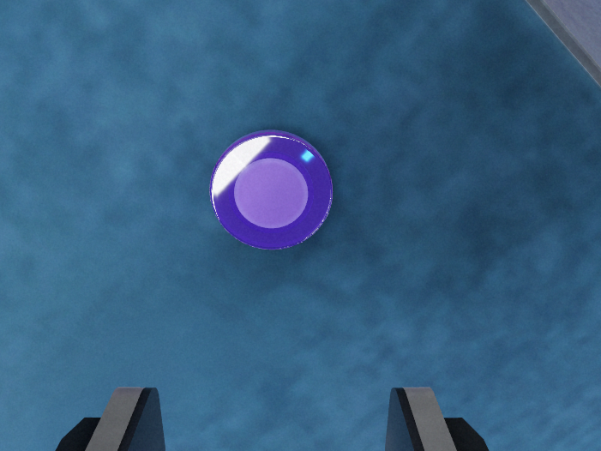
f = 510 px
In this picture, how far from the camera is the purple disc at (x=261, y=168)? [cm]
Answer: 12.2 centimeters or so.
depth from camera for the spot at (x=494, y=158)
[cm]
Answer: The depth is 12.8 centimeters.
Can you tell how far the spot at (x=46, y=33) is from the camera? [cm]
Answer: Looks like 11.6 centimeters.
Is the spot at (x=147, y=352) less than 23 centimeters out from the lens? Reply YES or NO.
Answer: YES.
